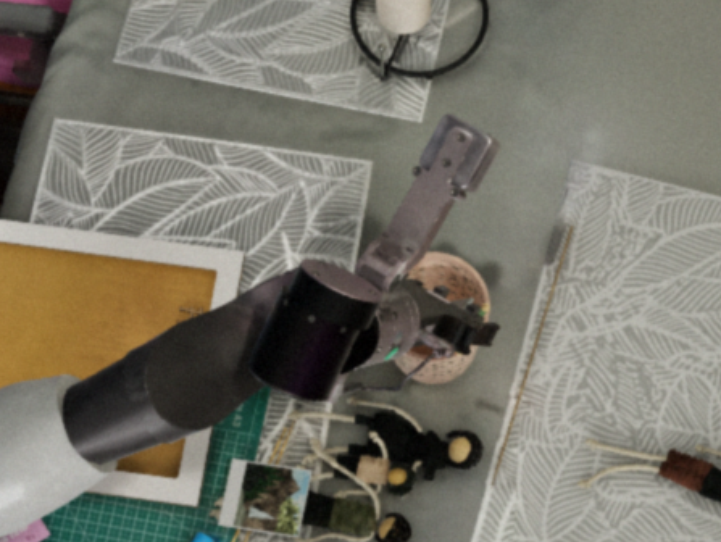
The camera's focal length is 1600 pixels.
**The black wire paper towel holder at column 458, row 62 is how far from the camera?
[A] 1.50 m [B] 2.27 m [C] 3.42 m [D] 1.00 m**
A

**2.7 m: is the leaf placemat at column 642, row 341 farther than that from the camera?
[A] Yes [B] No**
B

**What depth would a depth sensor at the camera report for the rope doll at column 716, row 481?
[A] 1.37 m [B] 2.77 m [C] 0.34 m [D] 0.68 m**
A

**Is pixel column 479, row 191 less than 0.7 m from the camera?
[A] Yes [B] No**
B

**Less than 0.65 m from the camera: is that where pixel column 515, row 23 is?
[A] No [B] Yes**
A

